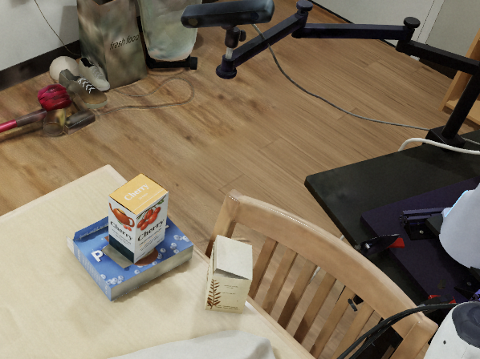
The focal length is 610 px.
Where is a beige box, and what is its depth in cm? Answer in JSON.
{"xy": [229, 292], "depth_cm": 109.5}
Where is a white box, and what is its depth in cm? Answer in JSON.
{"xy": [131, 213], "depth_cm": 105.4}
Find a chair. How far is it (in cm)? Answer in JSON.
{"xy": [384, 296], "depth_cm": 109.2}
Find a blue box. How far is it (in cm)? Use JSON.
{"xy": [96, 232], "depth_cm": 119.1}
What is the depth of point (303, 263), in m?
2.21
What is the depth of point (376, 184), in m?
1.36
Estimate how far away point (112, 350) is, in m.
1.07
